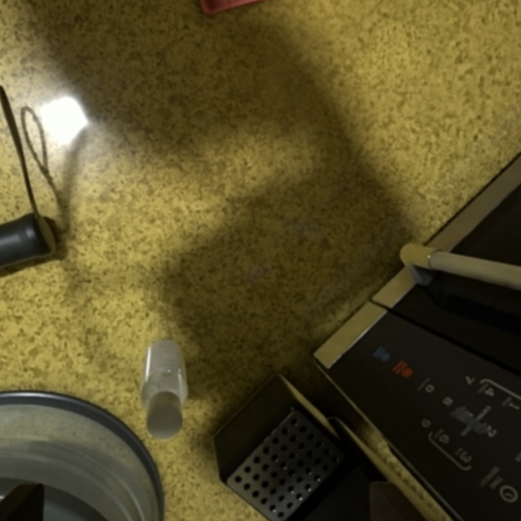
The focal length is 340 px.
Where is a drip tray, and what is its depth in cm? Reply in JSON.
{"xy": [284, 432], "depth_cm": 28.5}
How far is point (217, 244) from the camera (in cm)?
31.2
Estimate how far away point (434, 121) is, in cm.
33.4
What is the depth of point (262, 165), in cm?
31.0
